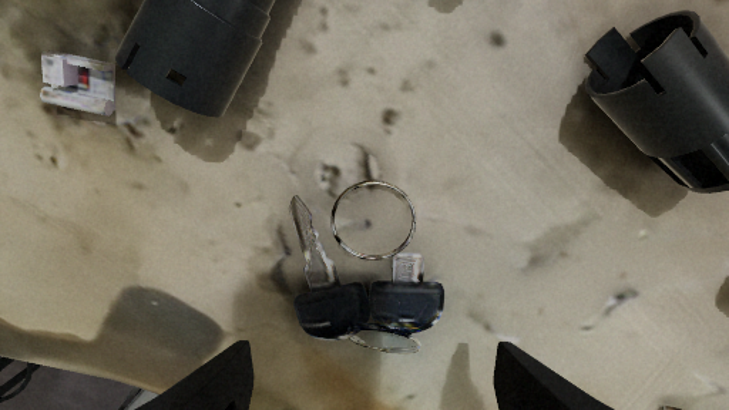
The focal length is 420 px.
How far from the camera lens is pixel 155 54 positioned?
3.28 inches

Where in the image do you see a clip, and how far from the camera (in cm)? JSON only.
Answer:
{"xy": [90, 84], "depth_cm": 10.9}

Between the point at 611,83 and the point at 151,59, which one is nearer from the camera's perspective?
the point at 151,59

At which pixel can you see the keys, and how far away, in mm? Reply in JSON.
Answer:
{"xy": [420, 305], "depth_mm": 128}

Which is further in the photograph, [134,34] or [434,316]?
[434,316]

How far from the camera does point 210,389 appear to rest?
0.271 feet

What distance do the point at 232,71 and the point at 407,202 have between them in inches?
2.27

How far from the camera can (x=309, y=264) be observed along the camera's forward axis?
0.413 ft

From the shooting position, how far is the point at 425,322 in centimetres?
13.1

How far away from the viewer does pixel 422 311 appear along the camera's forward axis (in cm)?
12.9

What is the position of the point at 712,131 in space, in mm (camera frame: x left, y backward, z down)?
(-75, -90, -16)

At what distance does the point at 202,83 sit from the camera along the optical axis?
0.088 metres

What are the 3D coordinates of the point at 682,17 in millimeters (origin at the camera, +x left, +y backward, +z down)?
(-70, -91, -41)

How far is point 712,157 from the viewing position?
0.094 meters

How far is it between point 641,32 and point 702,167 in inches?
1.41

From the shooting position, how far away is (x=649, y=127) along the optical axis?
0.094 m

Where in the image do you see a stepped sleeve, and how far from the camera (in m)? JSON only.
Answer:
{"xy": [202, 32], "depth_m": 0.083}

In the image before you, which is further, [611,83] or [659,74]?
[611,83]
